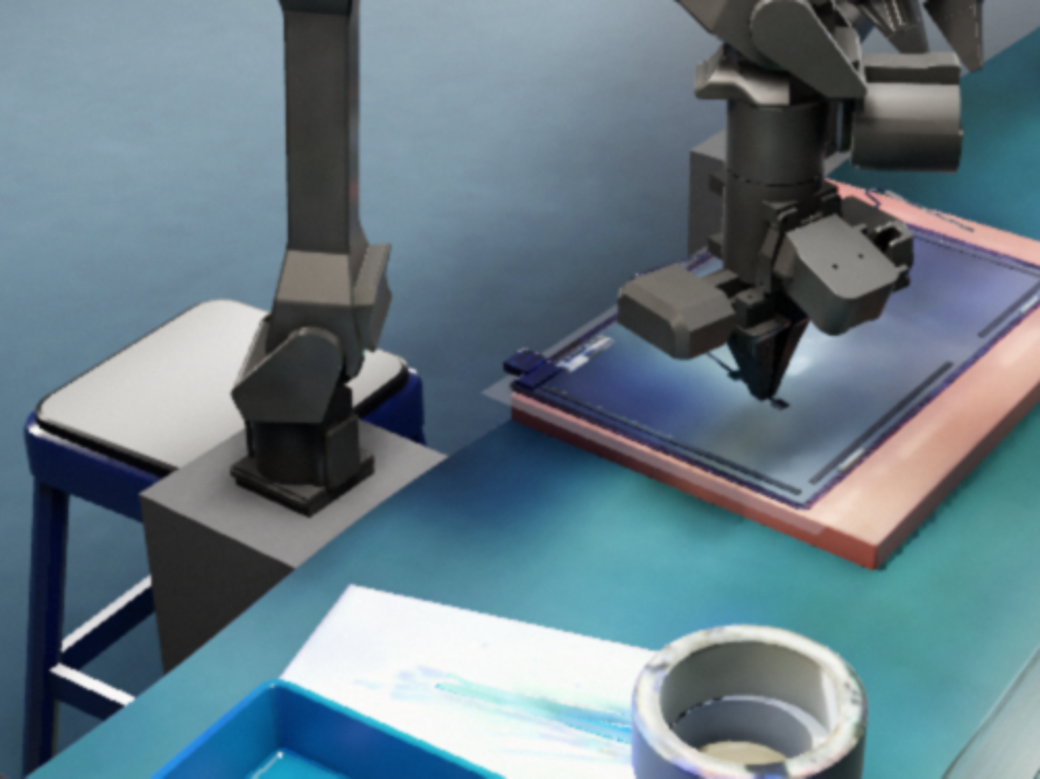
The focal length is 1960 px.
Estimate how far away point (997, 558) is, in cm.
117.0
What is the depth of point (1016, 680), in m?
1.074
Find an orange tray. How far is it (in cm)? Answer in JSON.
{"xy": [1007, 402], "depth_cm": 128.5}
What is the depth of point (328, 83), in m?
1.072
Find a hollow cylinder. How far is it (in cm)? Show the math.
Pixel: (777, 668)
Opposite edges: (632, 702), (868, 702)
Size in pixels = 868 - 632 = 236 px
True size ~ 11.1 cm
Distance = focal length * true size / size in pixels = 1960 * 11.1 / 236 = 92.2 cm
